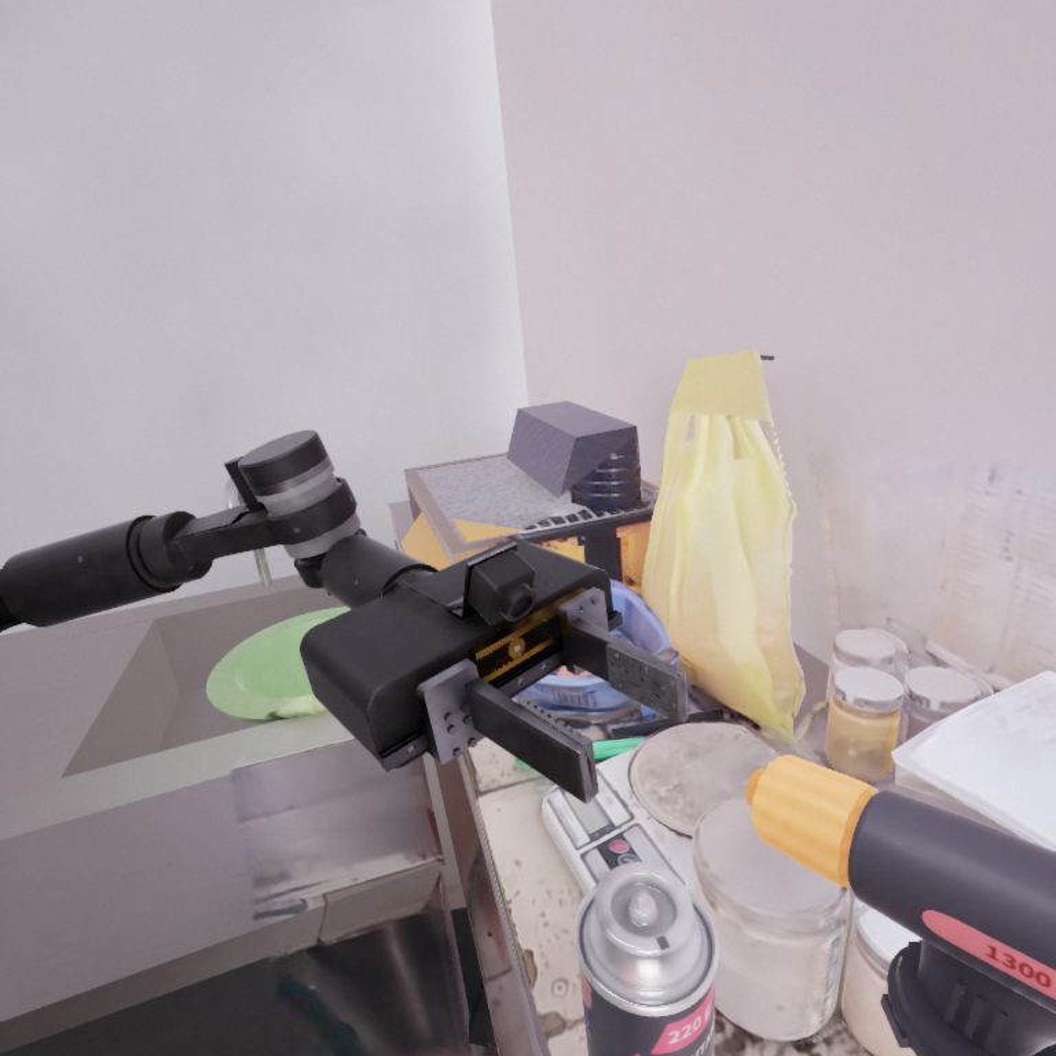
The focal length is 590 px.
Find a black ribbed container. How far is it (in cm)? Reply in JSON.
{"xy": [607, 454], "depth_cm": 82.1}
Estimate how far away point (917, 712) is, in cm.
52.0
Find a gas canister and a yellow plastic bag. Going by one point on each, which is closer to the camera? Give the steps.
Gas canister: at (660, 975), depth ≈ 24.4 cm
Yellow plastic bag: at (740, 521), depth ≈ 60.0 cm
Comparison: 24.4 < 60.0
Closer: gas canister
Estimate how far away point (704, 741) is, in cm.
55.9
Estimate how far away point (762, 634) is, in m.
0.577
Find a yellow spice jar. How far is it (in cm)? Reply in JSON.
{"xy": [858, 752], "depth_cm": 53.1}
